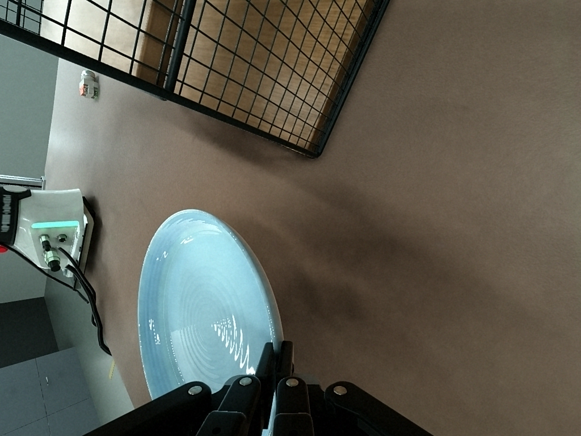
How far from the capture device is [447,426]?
0.575ft

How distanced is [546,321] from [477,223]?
0.065 metres

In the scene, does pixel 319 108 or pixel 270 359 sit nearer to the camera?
pixel 270 359

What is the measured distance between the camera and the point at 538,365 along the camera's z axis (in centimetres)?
14.9

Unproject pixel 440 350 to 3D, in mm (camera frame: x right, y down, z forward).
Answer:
(105, 93, 179)

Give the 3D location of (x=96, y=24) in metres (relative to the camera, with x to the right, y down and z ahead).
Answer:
(-0.119, -0.118, 0.156)

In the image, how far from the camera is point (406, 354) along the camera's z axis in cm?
19.2

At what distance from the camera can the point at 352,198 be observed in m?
0.222

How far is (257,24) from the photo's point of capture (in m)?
0.276

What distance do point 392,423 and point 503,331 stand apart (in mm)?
129

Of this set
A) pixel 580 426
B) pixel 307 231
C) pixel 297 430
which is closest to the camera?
pixel 297 430

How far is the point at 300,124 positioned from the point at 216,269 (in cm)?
14.9

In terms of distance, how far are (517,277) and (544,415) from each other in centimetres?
7.8

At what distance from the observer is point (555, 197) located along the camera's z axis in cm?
14.6

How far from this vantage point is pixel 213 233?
0.668ft

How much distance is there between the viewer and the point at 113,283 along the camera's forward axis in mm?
560

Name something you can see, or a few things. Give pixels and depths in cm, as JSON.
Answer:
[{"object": "black wire shelf", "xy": [293, 83], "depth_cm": 24.3}]

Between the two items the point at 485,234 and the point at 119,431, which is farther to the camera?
the point at 485,234
